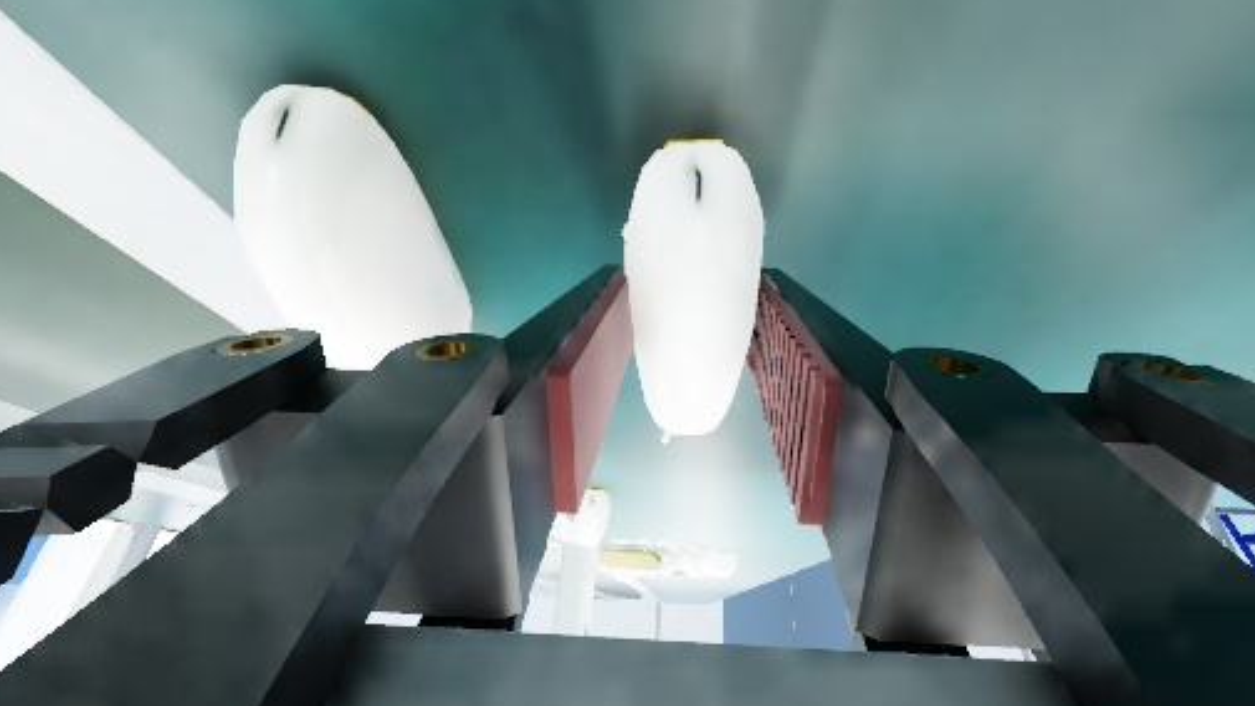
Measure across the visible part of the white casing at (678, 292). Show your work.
True size ≈ 2.7 cm
Opposite edges: (628, 292), (757, 292)
Size in pixels = 757 - 628 = 129 px
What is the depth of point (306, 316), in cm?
10.8
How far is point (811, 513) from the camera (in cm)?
6.3
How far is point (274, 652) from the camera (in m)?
0.017
